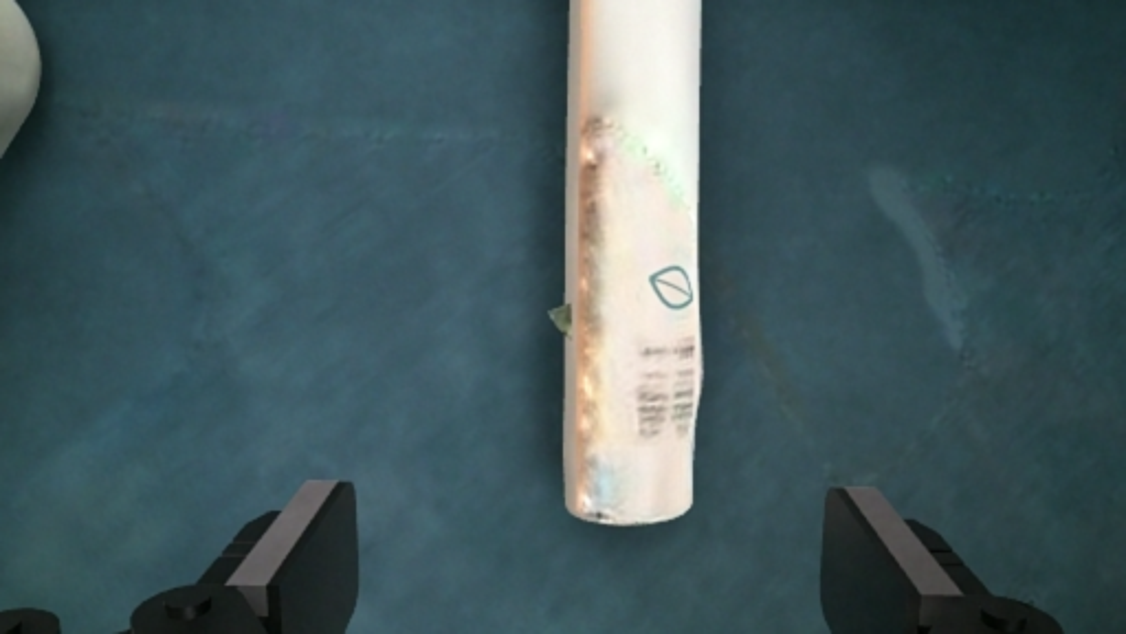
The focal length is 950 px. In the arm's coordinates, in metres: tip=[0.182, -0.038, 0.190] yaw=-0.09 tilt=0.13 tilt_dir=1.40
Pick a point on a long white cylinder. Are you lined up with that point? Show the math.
Long white cylinder: pixel (656, 333)
Spot straight below the gripper: (581, 413)
Offset right in the picture ~ 0.020 m
Offset up in the picture ~ 0.023 m
Picture right, in the arm's axes = (cos(yaw), sin(yaw)) = (cos(-0.09), sin(-0.09)) = (0.996, -0.090)
Picture up, in the arm's axes = (-sin(yaw), cos(yaw)) = (0.090, 0.996)
Move = offset right * picture right + offset up * picture up = 0.020 * (0.996, -0.090) + 0.023 * (0.090, 0.996) = (0.022, 0.021) m
New position = tip + move = (0.182, -0.038) + (0.022, 0.021) = (0.204, -0.017) m
Length of the move = sqrt(0.022**2 + 0.021**2) = 0.030 m
Lined up (within 0.02 m)? 0.030 >= 0.02, so no
